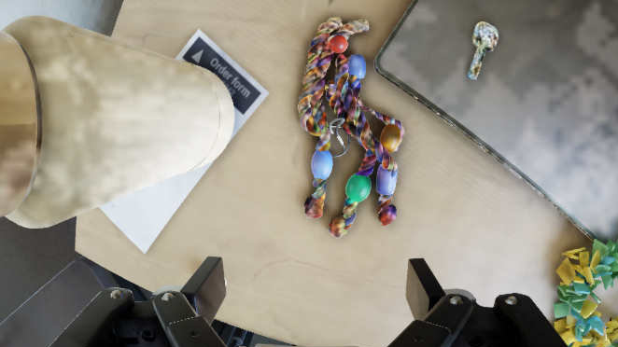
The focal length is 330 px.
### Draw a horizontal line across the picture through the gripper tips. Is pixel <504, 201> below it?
No.

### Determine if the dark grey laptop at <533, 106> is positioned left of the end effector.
no

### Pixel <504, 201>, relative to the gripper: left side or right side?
That's right.

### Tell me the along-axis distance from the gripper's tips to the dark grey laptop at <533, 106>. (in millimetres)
Roughly 116 millimetres.

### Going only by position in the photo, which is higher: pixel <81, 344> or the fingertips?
The fingertips are higher in the photo.

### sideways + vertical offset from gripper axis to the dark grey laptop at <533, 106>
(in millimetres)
It's 194 millimetres to the right and 85 millimetres up.

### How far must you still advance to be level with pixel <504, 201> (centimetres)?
Still 13.5 centimetres.

